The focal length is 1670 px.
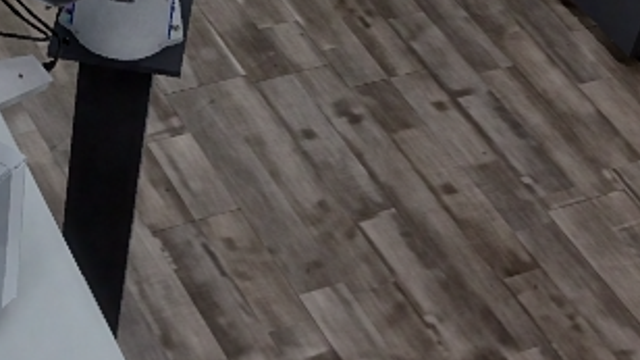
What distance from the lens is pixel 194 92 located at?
3.553m

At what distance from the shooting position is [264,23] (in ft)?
12.326

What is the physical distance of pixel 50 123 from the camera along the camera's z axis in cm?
341.0

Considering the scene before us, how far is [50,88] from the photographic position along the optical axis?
137.26 inches

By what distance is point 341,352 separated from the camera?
3115 mm

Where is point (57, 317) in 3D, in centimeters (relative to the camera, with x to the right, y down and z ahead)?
(-32.7, 17.2, 207.3)

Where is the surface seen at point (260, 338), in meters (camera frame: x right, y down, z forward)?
(-0.110, 0.291, 3.105)

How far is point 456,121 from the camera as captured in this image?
3629 mm

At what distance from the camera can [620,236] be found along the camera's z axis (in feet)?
11.364

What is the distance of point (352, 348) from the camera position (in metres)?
3.127

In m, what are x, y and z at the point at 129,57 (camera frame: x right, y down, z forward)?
(-0.278, -0.179, 2.435)

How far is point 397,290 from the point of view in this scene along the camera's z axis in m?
3.251
